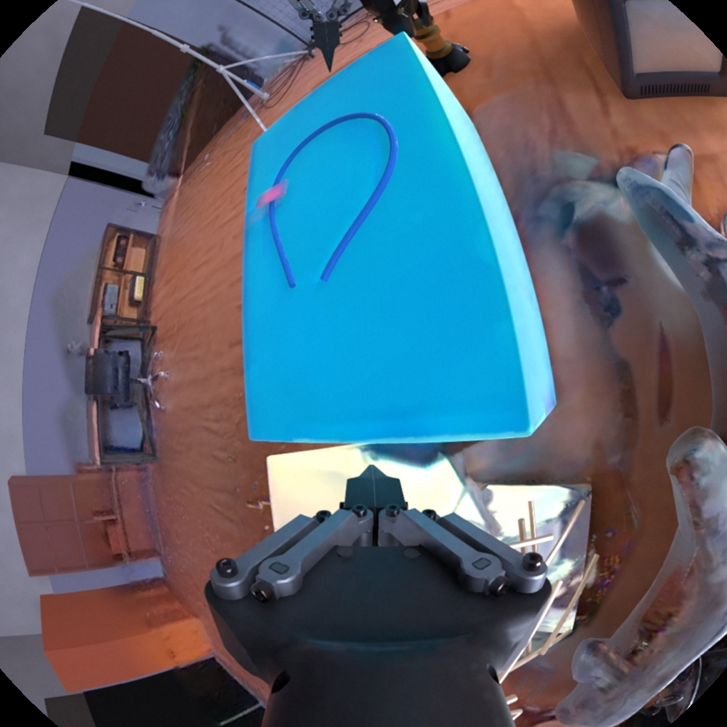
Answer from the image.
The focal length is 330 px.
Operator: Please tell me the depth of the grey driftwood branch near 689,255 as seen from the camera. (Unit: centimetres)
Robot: It's about 13.9 cm away.
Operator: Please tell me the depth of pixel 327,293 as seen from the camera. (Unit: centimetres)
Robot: It's about 20.8 cm away.
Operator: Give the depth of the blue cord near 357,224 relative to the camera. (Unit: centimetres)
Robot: Its depth is about 19.2 cm.
